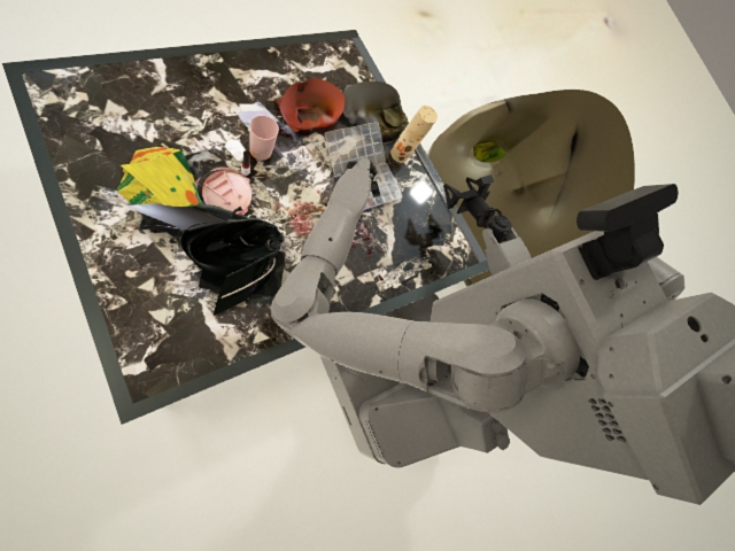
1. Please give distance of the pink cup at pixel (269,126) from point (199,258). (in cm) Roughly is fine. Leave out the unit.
45
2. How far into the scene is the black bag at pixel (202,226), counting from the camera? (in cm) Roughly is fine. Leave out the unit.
106
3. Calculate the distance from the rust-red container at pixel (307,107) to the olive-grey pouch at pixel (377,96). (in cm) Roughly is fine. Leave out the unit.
25
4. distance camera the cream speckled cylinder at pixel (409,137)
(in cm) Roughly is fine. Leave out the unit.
129
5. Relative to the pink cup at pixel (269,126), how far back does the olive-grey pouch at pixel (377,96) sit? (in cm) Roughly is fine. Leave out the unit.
20
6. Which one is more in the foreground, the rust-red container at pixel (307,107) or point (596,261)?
point (596,261)
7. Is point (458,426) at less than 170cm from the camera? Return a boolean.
True
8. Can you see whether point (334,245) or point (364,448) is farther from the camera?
point (364,448)
